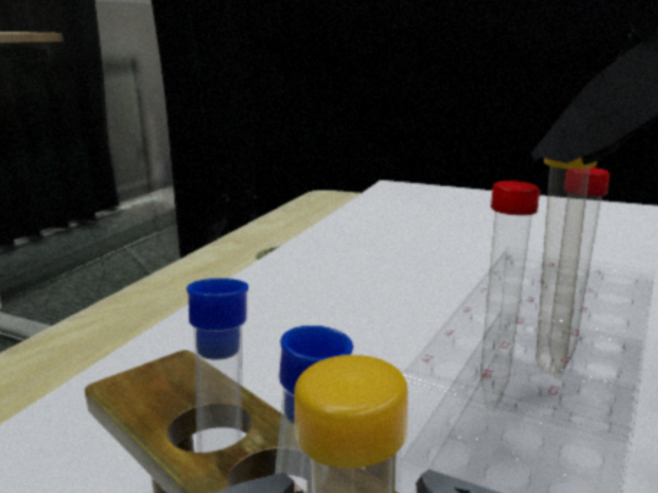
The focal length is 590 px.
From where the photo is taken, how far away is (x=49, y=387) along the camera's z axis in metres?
0.38

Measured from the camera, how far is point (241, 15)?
1.57 m

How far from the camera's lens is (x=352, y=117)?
163.6cm

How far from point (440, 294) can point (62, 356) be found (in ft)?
0.87

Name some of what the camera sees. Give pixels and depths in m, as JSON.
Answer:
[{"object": "red capped tube", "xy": [505, 231], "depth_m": 0.258}, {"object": "blue capped tube", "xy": [222, 401], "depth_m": 0.167}]

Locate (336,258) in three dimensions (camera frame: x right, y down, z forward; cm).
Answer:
(0.8, 1.1, 52.2)

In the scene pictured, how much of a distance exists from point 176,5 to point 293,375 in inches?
61.62

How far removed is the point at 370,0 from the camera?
1495 millimetres

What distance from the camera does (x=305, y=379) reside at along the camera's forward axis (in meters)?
0.11

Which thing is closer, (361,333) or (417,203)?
(361,333)

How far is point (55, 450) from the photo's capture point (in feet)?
0.97

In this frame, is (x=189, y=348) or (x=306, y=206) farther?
(x=306, y=206)

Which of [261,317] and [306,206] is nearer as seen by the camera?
[261,317]

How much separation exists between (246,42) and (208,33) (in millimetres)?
98

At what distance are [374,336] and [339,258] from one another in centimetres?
14.2

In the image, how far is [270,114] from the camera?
176.8 cm

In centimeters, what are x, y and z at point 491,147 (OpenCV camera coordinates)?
(41.4, -25.1, 147.4)

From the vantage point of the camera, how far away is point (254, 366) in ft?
1.18
